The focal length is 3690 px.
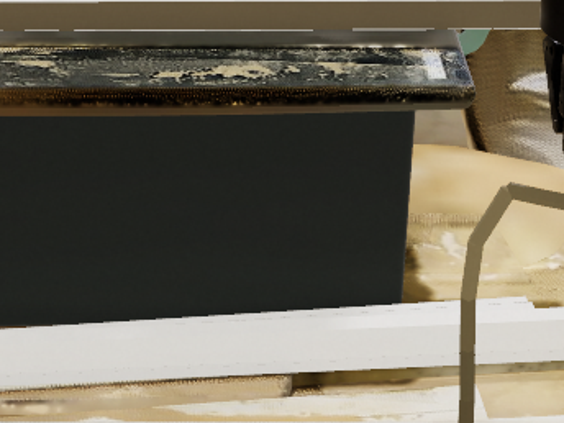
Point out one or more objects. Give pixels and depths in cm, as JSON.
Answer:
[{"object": "brown cord", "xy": [466, 351], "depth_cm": 224.3}]

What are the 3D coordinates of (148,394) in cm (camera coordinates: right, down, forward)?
(-10.2, 14.0, 282.6)

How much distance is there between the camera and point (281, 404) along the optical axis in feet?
9.272

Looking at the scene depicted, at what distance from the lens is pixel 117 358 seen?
2.831 meters

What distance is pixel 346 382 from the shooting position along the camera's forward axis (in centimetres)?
287.7

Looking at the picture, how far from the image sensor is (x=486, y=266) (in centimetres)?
304.8

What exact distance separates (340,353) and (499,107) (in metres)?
1.116

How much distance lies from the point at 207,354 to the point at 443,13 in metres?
0.326

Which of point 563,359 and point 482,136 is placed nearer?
point 563,359

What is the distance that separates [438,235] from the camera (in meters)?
3.090

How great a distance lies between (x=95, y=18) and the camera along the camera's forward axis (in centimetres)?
286.1

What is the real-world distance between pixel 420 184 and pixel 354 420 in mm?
406

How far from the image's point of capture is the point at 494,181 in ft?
10.430

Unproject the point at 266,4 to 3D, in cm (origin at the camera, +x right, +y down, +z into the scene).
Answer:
(-1.2, -16.2, 287.0)

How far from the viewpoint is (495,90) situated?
393.2 centimetres

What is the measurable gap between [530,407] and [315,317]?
0.191 meters

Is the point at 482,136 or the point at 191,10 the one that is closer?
the point at 191,10
